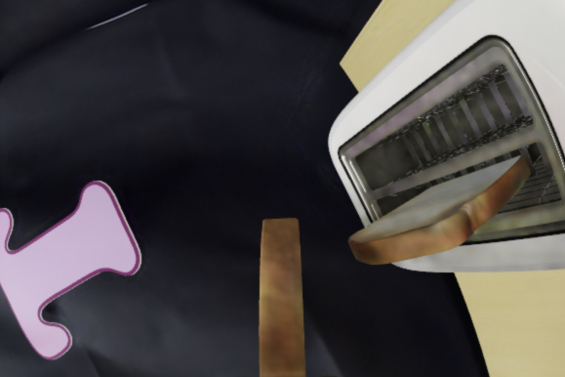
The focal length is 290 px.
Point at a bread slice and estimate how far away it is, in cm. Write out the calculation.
Pixel: (282, 286)
Opposite edges: (259, 321), (303, 321)
Size in the image = 303 - 259 = 44 px
True size: about 1.7 cm
Depth = focal length * true size / size in the image = 290 * 1.7 / 44 = 11.2 cm
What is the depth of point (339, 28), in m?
0.592
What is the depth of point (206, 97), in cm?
50.8
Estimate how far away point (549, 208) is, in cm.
8.9
